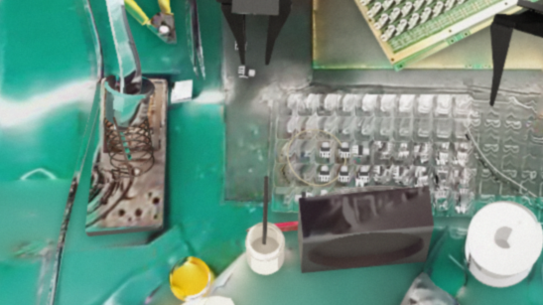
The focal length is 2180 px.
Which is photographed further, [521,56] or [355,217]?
[521,56]

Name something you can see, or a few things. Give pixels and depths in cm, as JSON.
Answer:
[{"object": "black cooling fan", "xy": [341, 223], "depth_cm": 197.9}, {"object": "yellow handled pliers", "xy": [162, 28], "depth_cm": 216.1}, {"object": "clear tray", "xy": [516, 138], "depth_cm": 212.6}, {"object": "brown soldering iron stand", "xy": [116, 211], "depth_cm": 209.3}]

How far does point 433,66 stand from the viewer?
2153mm

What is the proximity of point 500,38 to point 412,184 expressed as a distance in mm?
200

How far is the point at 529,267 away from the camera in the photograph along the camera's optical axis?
208.2 cm

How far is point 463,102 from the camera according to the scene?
2.138 m

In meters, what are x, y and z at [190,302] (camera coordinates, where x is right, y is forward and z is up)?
(-0.077, 2.064, -0.142)

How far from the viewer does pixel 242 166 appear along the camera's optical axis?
2120mm

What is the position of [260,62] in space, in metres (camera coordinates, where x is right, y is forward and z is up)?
(-0.011, 2.155, 0.089)

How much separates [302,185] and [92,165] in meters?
0.204

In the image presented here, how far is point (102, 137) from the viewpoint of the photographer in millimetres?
2116

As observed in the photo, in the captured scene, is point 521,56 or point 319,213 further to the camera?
point 521,56

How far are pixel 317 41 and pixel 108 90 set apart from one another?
0.245 metres

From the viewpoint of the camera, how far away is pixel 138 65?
203.1 cm

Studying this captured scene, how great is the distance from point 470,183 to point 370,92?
5.28 inches

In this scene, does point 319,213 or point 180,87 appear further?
point 180,87

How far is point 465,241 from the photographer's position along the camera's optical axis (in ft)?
6.852

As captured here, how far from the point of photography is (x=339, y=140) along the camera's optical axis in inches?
83.42
